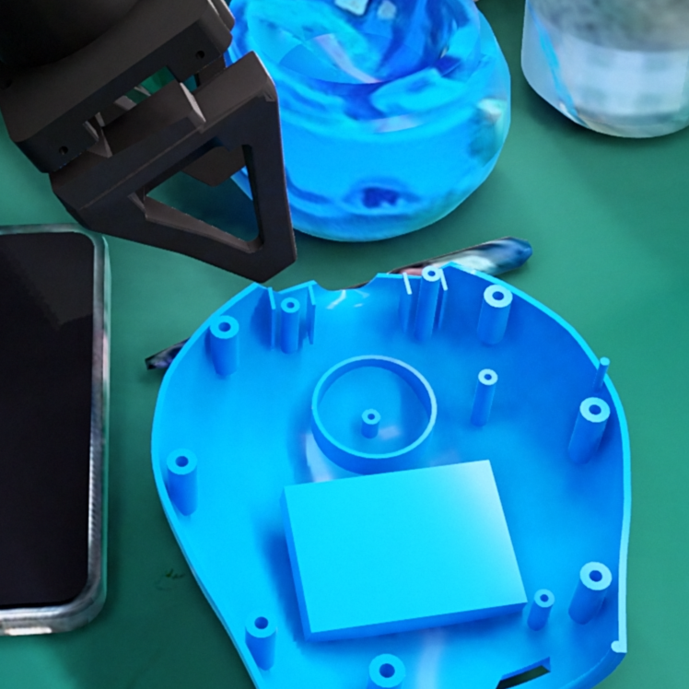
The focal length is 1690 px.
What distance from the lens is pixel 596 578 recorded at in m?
0.454

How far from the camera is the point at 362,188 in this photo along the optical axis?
0.572 m

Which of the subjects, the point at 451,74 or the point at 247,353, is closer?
the point at 247,353

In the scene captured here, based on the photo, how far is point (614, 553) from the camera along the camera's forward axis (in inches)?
18.17

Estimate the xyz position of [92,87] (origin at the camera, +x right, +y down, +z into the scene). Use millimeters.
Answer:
(-67, -68, 453)

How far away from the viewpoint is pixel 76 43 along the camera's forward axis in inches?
18.37

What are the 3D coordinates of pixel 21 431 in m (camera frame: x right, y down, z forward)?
(-0.100, 0.027, 0.527)

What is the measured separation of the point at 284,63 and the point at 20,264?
4.77 inches

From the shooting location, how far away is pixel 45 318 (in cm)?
56.0

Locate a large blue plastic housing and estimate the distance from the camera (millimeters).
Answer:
[341,442], 529 millimeters

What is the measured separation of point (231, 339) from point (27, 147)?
8.1 cm

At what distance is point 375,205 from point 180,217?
95mm

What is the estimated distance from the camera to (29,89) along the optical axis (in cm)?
46.8

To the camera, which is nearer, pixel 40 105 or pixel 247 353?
pixel 40 105

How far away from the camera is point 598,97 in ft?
2.087

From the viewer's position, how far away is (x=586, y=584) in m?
0.448

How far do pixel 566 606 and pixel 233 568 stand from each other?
0.096m

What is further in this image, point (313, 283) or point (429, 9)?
point (429, 9)
